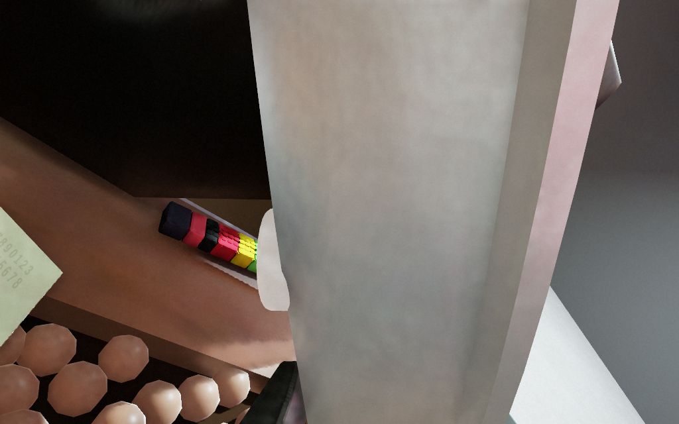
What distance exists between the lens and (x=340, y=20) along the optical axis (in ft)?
0.127

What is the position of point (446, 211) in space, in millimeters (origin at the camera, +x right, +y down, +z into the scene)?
(11, 0, 45)

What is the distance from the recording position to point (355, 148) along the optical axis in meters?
0.044

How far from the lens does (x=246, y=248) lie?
0.264 metres

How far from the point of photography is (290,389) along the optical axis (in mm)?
85

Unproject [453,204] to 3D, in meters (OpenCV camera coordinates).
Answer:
(0.012, -0.001, 0.045)

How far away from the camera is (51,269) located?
0.180 meters

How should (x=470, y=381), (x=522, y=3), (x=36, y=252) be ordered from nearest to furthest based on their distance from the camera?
(x=522, y=3), (x=470, y=381), (x=36, y=252)

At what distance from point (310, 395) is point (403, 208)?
49 millimetres

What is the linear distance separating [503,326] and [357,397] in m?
0.031

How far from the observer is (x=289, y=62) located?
4.4cm

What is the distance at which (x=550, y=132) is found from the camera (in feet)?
0.116

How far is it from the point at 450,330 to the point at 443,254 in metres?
0.012

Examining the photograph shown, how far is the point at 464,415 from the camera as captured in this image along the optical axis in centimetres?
6.2

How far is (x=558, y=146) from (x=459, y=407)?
0.043m

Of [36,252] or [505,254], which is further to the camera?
[36,252]

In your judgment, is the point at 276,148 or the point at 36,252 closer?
the point at 276,148
